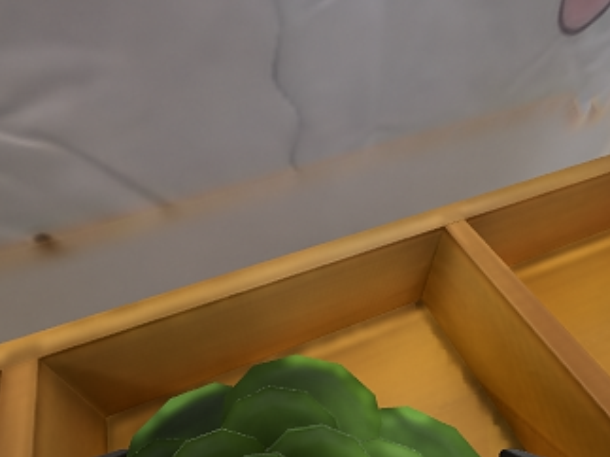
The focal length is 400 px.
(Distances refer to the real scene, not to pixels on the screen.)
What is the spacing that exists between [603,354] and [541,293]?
0.099ft

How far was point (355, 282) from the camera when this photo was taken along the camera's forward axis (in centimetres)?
13.7

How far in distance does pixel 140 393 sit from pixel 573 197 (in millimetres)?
174

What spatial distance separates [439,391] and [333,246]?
65mm

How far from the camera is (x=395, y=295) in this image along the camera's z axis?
0.15m

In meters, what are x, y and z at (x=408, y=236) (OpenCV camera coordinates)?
(0.034, 0.004, 0.131)

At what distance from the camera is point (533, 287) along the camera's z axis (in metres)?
0.17

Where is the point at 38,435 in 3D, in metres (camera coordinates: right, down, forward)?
(-0.061, 0.048, 0.094)

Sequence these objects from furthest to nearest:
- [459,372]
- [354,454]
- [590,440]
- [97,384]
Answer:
[459,372]
[97,384]
[590,440]
[354,454]

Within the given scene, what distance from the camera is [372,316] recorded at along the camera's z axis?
0.16 meters

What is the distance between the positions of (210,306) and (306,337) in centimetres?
4.8

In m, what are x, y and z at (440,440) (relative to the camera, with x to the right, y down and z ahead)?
(0.021, 0.033, 0.060)

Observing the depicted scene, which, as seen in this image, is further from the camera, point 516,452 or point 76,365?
point 76,365

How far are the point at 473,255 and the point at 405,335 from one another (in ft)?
0.15

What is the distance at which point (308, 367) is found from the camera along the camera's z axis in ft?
0.21

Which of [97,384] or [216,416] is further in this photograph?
[97,384]

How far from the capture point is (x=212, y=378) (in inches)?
5.69

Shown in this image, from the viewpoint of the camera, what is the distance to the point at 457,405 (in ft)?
0.44

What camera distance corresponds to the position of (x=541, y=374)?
10.8 cm

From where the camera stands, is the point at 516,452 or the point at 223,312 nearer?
the point at 516,452

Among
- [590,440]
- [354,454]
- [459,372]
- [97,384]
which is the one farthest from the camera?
[459,372]

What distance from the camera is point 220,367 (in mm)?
142

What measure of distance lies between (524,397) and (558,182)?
8.0 cm
